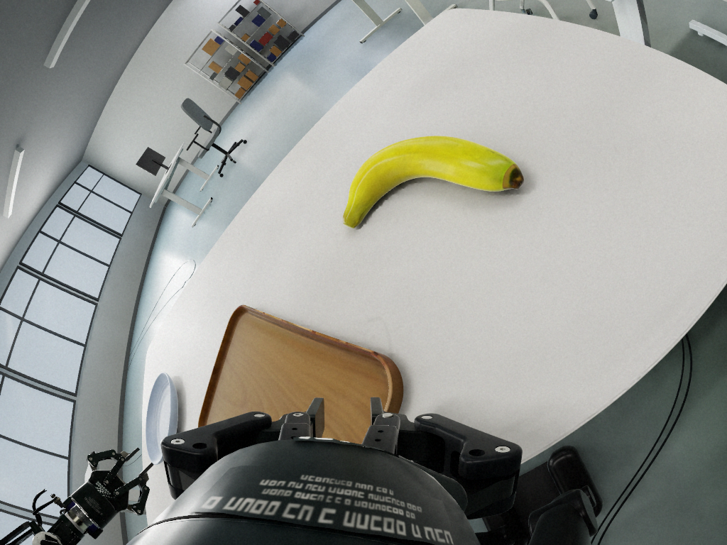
Which of the two, the spot at pixel (638,286) or the yellow banana at (367,183), is further from the camera?
The yellow banana at (367,183)

Which of the two, the spot at pixel (334,314) or the light blue plate at (165,403), is further from the camera?
The light blue plate at (165,403)

Which of the two, the spot at pixel (691,162) or the spot at pixel (385,85), is further from the camera?
The spot at pixel (385,85)

Which of the two, the spot at pixel (268,224) or the spot at pixel (596,97), is further from the camera?
The spot at pixel (268,224)

How far is the spot at pixel (478,240) from where the picture was taken, in cm? Roughly is fine. Write numbers in words.
Twenty-four centimetres

